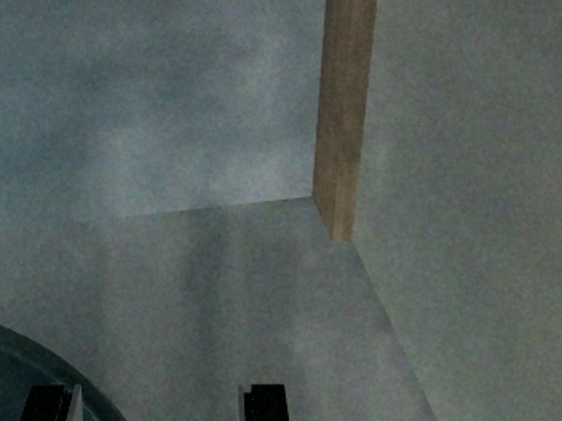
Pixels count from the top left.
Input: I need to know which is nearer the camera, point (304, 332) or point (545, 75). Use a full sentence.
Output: Of point (304, 332) and point (545, 75), the camera is closer to point (545, 75).
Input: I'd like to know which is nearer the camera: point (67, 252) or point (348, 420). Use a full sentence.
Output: Comparing point (67, 252) and point (348, 420), the smaller distance from the camera belongs to point (348, 420).
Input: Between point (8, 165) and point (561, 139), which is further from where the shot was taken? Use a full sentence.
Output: Depth comparison of point (561, 139) and point (8, 165): the farther is point (8, 165).
